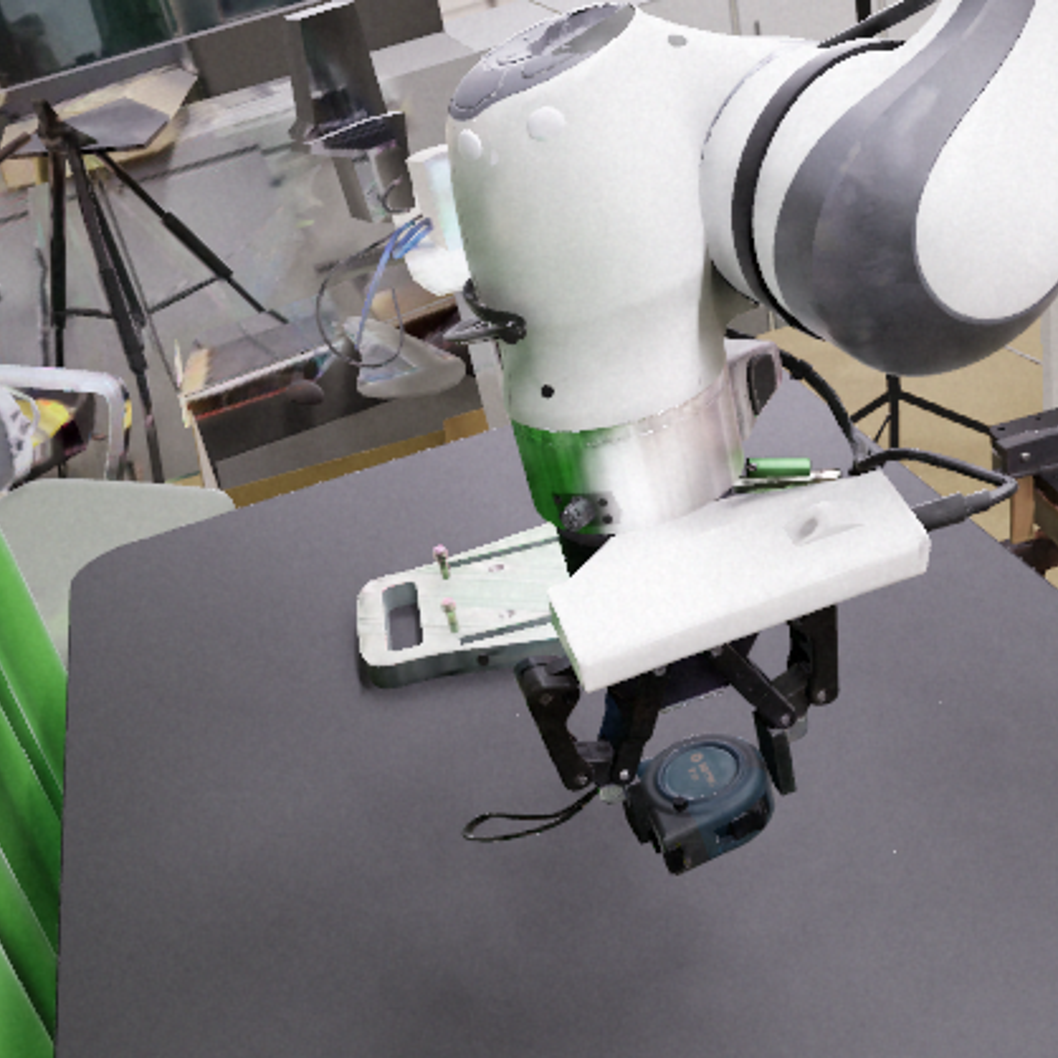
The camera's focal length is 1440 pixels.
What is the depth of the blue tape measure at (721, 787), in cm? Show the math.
Physical span ≈ 5.8 cm
Edges: (650, 820), (766, 767)
Span in pixels = sqrt((766 - 650)^2 + (820 - 767)^2) = 128 px
Distance from the camera = focal length * physical span / span in pixels = 1440 * 5.8 / 128 = 65.2 cm
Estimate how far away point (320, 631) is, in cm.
113.7
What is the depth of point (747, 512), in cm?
53.1
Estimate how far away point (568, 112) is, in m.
0.475
